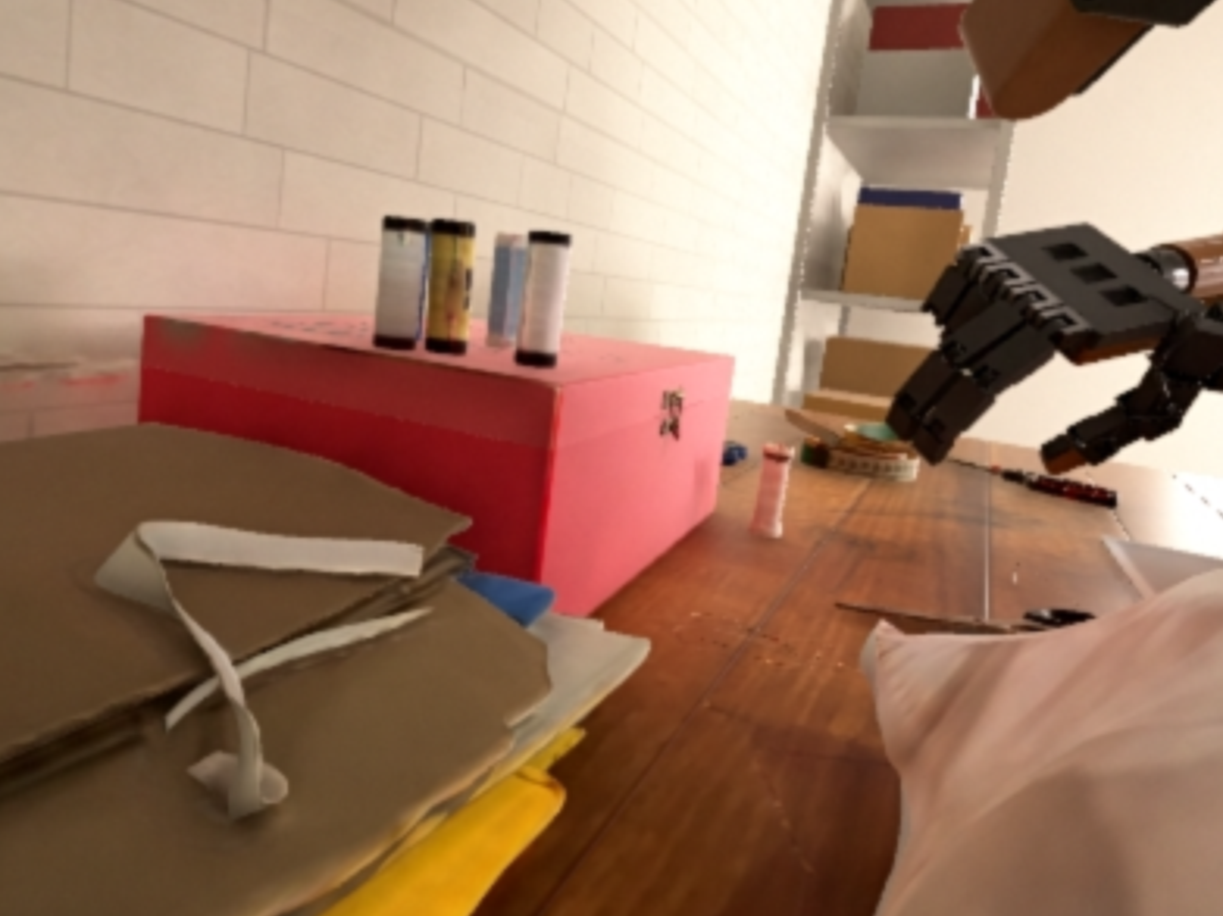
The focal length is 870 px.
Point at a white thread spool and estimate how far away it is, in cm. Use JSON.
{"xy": [401, 301], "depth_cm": 36.0}
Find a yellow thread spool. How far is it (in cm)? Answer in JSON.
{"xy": [458, 298], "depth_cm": 36.6}
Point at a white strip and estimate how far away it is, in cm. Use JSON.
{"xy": [251, 792], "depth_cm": 14.3}
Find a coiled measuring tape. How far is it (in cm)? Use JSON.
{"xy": [886, 464], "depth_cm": 76.4}
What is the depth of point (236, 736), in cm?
16.5
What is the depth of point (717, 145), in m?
1.463
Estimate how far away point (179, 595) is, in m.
0.206
